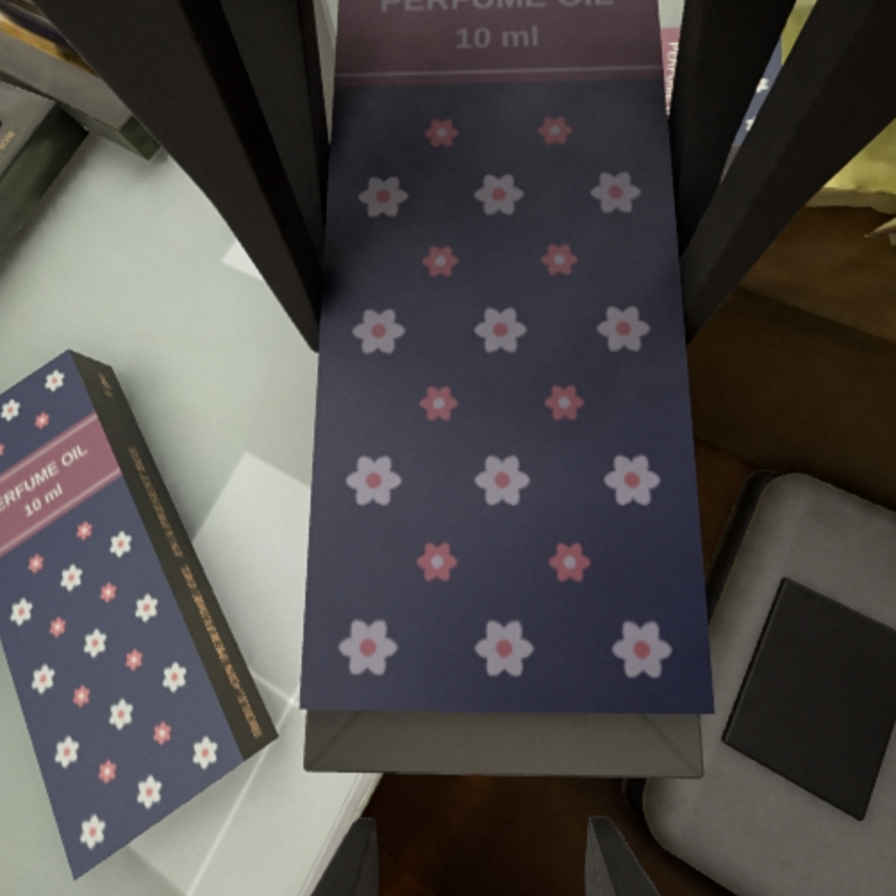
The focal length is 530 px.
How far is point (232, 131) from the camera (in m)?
0.06
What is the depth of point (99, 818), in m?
0.16
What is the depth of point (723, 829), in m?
0.57
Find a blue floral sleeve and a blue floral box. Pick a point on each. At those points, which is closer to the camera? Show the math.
Blue floral sleeve: at (504, 352), depth ≈ 8.6 cm
Blue floral box: at (97, 645), depth ≈ 17.4 cm
Compare the depths: 8.6 < 17.4
Closer to the camera: blue floral sleeve
